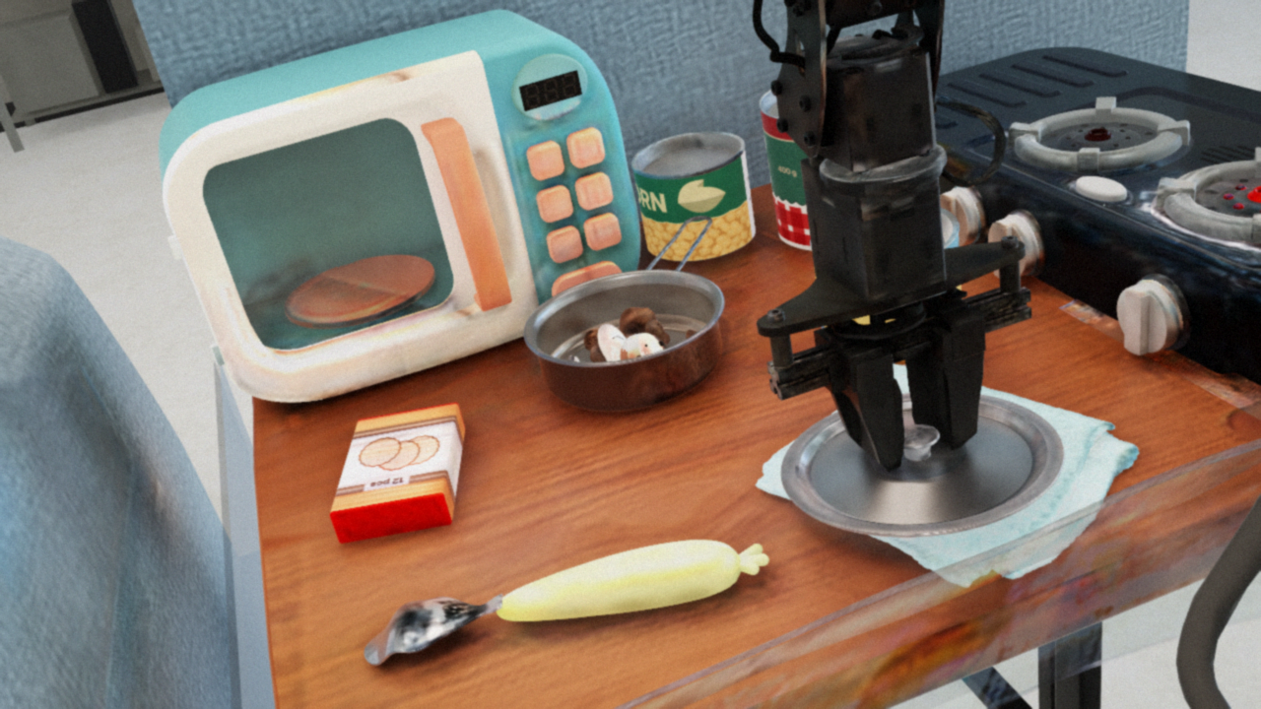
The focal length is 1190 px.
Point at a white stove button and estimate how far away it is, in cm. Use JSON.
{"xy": [1114, 189], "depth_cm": 55.8}
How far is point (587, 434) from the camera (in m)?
0.533
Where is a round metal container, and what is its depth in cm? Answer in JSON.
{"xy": [690, 356], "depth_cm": 53.9}
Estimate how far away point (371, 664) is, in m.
0.416
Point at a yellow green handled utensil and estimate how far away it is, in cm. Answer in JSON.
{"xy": [665, 574], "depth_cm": 40.9}
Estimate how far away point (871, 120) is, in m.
0.371
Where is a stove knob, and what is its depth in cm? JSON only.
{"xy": [1146, 332], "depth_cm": 50.1}
